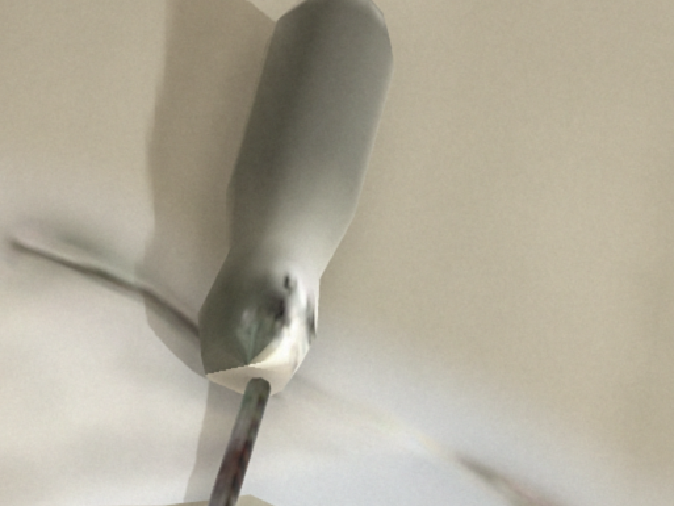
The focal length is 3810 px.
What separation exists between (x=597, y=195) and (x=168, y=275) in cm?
8.6

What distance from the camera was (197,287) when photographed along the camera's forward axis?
513 mm

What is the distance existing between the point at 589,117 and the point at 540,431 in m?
0.075

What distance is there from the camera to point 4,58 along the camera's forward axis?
52.4cm

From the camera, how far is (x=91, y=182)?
0.516 meters

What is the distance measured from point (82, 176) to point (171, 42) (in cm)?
3.7

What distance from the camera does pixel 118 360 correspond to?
1.613 feet

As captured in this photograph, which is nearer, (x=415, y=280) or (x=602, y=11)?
(x=415, y=280)

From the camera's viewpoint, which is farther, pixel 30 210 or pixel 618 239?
pixel 618 239

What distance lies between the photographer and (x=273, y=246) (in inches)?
19.91

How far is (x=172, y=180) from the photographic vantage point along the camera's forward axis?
52.4 cm

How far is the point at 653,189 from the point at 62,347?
0.123 metres

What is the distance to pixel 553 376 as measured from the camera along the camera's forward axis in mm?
533

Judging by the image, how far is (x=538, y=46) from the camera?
1.935ft

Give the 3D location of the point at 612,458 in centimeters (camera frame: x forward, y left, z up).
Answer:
(52.8, -3.8, -2.8)

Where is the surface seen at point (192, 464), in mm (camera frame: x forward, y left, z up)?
(487, 18, -27)

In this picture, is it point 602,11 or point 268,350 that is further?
point 602,11
